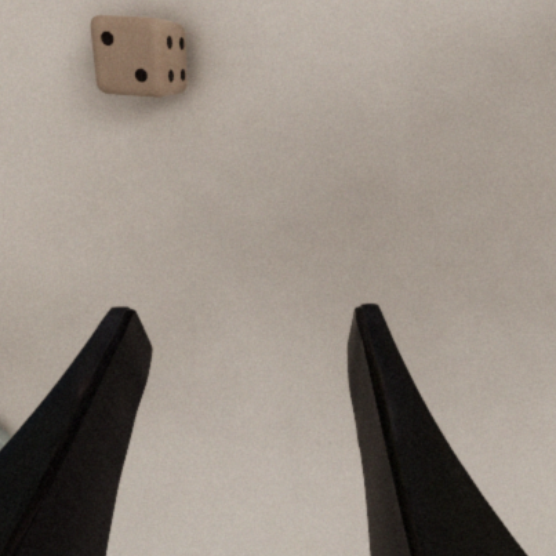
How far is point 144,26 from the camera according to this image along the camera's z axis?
0.479 feet

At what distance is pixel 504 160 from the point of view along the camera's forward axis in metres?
0.176

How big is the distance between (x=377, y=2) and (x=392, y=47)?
0.063 feet

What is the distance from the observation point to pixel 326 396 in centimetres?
25.9

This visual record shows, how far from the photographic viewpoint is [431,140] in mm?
177

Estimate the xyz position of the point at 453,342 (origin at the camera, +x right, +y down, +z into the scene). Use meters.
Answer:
(0.095, 0.032, 0.226)

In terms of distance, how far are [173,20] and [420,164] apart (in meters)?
0.129

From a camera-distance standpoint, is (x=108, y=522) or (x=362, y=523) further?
(x=362, y=523)

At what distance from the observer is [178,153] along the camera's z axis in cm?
20.0

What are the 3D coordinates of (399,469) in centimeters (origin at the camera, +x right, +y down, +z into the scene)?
(2.2, 3.2, 7.9)

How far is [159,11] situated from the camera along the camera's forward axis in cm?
16.9

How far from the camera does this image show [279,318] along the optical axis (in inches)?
9.35

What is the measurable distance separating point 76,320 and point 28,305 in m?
0.031

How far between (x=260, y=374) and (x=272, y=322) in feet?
0.126

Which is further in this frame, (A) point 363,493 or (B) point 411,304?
(A) point 363,493

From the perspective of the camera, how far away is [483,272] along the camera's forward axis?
0.669 feet

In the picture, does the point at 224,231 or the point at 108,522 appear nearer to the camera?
the point at 108,522
